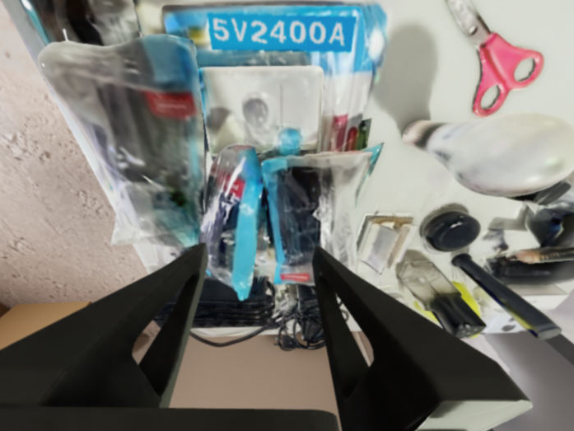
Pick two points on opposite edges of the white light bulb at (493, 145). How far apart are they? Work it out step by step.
Actual span ≈ 5.1 cm
Edges: (491, 117), (498, 196)
Span in the image = √((498 − 491)² + (196 − 117)²) = 79 px
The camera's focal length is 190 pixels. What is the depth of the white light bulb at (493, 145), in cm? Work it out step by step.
Depth = focal length × actual span ÷ span in the image = 190 × 5.1 ÷ 79 = 12.3 cm
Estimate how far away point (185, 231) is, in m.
0.194
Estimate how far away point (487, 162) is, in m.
0.115
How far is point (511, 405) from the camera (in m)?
0.036
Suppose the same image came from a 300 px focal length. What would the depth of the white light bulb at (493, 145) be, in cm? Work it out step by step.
Depth = focal length × actual span ÷ span in the image = 300 × 5.1 ÷ 79 = 19.4 cm
